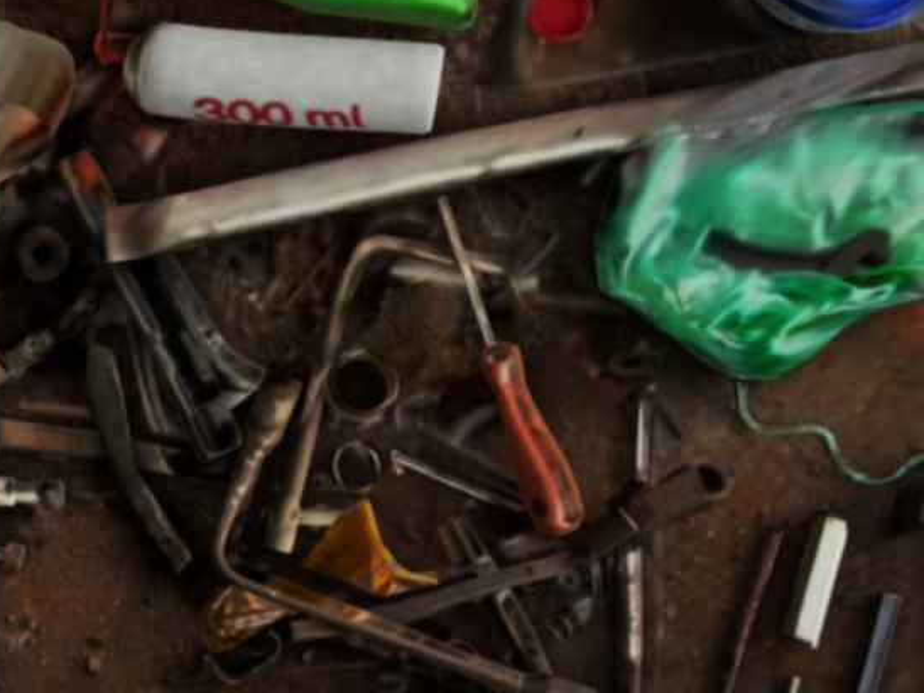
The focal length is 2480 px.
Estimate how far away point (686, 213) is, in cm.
136.0
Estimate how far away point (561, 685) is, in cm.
133.4
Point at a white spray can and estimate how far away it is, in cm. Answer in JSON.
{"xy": [272, 92], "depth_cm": 134.9}
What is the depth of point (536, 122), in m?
1.37
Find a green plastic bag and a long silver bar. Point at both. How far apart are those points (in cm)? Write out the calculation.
Green plastic bag: pixel (840, 239), depth ~ 135.6 cm
Long silver bar: pixel (343, 186), depth ~ 136.2 cm
Difference in the image plane ~ 27.3 cm
Depth difference = 136.2 - 135.6 = 0.6 cm
Straight-line distance = sqrt(difference in the image plane**2 + depth difference**2) = sqrt(27.3**2 + 0.6**2) = 27.3 cm
